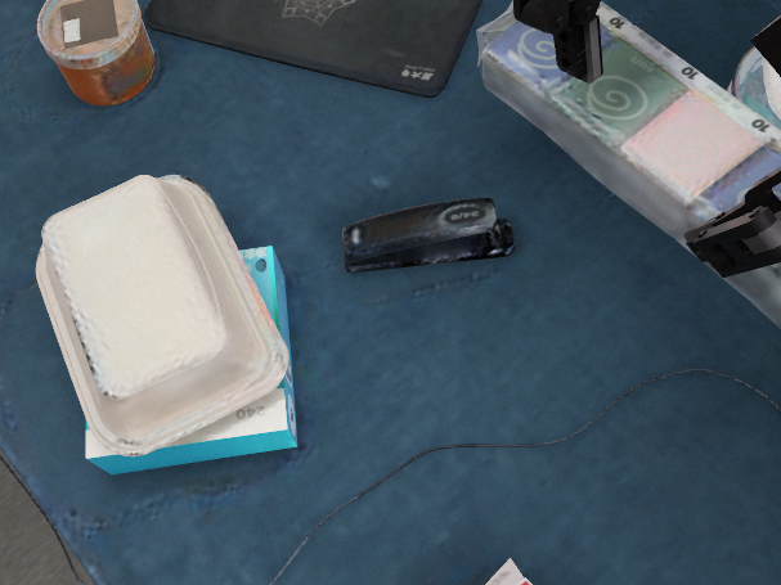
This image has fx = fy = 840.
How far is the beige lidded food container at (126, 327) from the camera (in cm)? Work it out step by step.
Actual span ≈ 16.9 cm
Edge pixels: (96, 195), (206, 425)
Span in pixels = √((206 − 96)² + (425 − 195)²) = 255 px
Depth = focal length × actual span ÷ span in pixels = 840 × 16.9 ÷ 255 = 55.7 cm
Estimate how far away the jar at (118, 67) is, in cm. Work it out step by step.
Actual span ≈ 7.8 cm
Edge pixels: (72, 90), (152, 51)
Span in pixels = √((152 − 72)² + (90 − 51)²) = 89 px
Depth = focal length × actual span ÷ span in pixels = 840 × 7.8 ÷ 89 = 73.6 cm
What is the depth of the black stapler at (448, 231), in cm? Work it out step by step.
Actual span ≈ 12.8 cm
Edge pixels: (343, 242), (511, 225)
Span in pixels = √((511 − 343)² + (242 − 225)²) = 169 px
Depth = focal length × actual span ÷ span in pixels = 840 × 12.8 ÷ 169 = 63.6 cm
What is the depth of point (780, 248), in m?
0.39
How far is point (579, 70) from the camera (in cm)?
43.0
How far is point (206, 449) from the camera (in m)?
0.58
